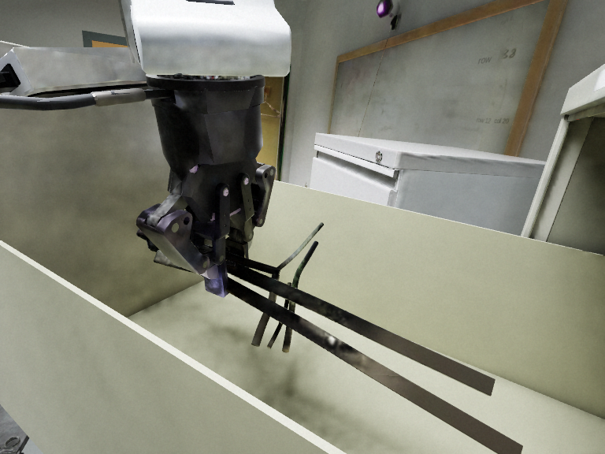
camera-to-pixel (x=396, y=85) distance (inches) = 72
farthest of pixel (x=492, y=42) and pixel (x=575, y=91) = pixel (x=492, y=42)
measured depth of pixel (x=287, y=259) (inches) = 12
pixel (x=24, y=221) range from camera (inches) = 11
